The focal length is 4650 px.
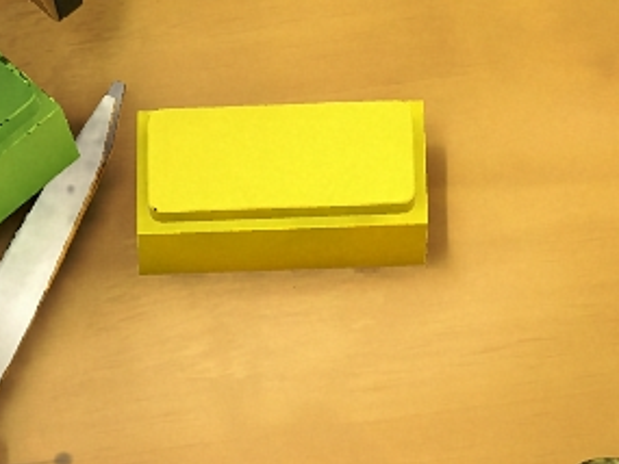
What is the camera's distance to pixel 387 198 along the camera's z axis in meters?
1.009

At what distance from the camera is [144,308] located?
102.6 cm

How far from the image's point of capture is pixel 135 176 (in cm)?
104.3

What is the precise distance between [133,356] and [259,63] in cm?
8.0

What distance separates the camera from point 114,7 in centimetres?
106.5

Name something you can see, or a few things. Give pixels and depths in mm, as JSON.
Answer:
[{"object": "yellow block", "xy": [203, 181], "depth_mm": 1013}]

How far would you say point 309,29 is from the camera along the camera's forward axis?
3.480 ft

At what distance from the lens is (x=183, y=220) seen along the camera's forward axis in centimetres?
101.3

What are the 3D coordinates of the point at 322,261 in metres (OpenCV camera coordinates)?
(0.003, 0.006, 1.025)

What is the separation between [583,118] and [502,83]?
2.0 centimetres

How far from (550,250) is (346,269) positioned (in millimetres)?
45

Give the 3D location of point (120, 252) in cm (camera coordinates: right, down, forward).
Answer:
(-4.2, 0.5, 103.3)

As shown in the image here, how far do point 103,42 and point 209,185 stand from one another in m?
0.064

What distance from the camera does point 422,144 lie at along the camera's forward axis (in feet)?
3.351

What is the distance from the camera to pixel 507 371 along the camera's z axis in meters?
1.015
